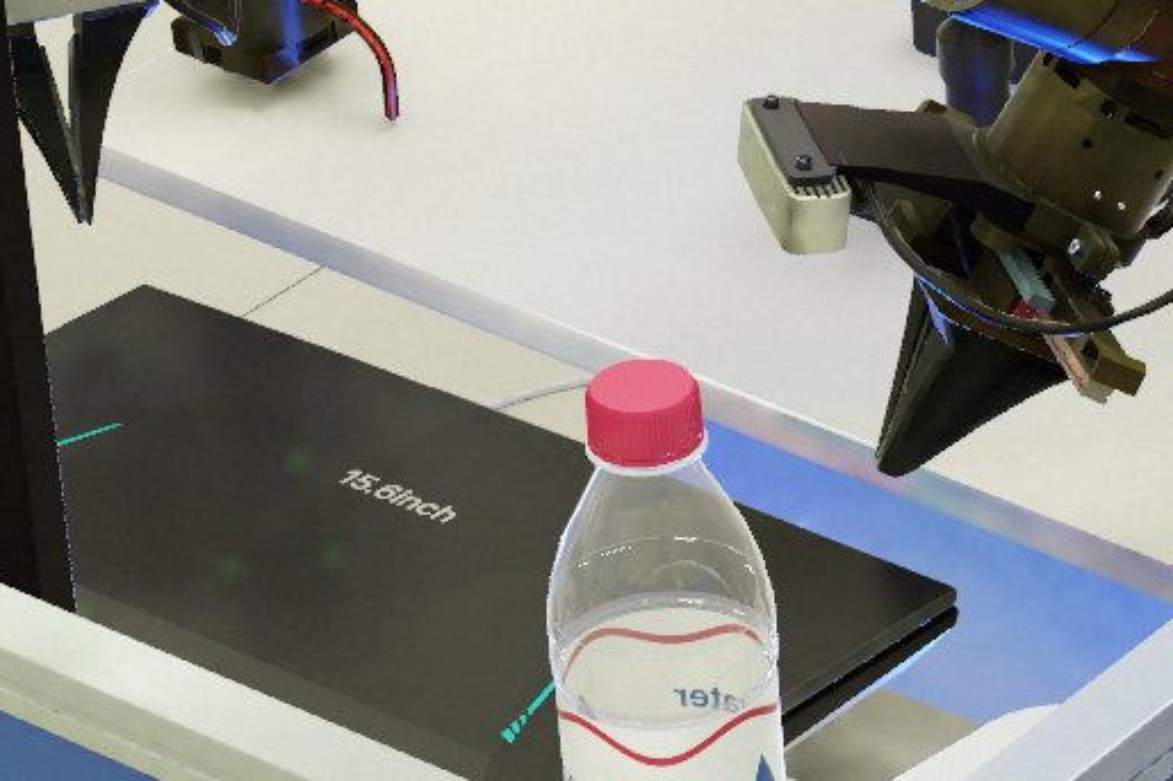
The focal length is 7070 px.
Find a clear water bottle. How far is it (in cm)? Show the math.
Location: (682, 652)
Endpoints: (547, 615), (773, 602)
Span in the image = √((773 − 547)² + (615 − 602)²) = 226 px
True span ≈ 6.4 cm
Depth = focal length × true span ÷ span in the image = 7070 × 6.4 ÷ 226 = 200.2 cm
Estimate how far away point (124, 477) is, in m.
2.343
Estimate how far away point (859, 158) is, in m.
2.216
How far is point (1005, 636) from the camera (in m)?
2.681
